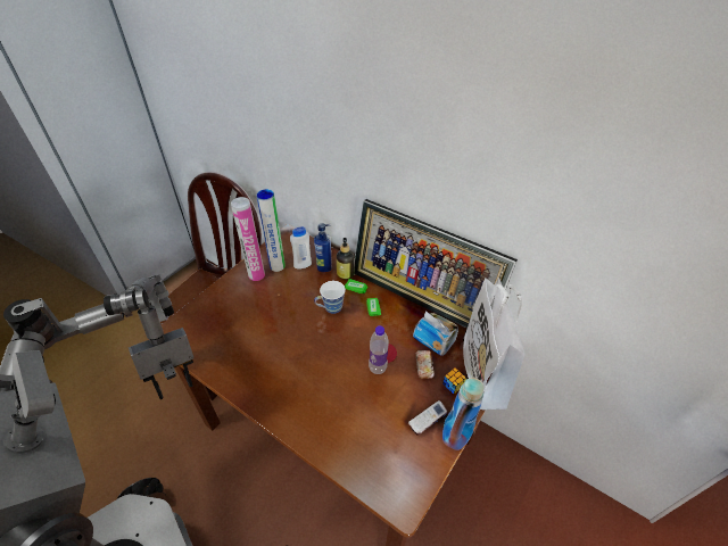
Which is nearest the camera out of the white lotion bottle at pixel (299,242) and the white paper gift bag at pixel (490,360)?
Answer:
the white paper gift bag
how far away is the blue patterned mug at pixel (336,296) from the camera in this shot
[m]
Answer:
1.83 m
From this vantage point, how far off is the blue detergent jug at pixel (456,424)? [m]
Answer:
1.34 m
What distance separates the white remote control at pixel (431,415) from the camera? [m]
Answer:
1.50 m
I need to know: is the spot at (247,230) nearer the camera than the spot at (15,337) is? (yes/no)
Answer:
no
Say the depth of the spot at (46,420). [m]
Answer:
1.02 m
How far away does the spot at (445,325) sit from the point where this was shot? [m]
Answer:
1.67 m
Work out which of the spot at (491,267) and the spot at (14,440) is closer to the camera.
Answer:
the spot at (14,440)
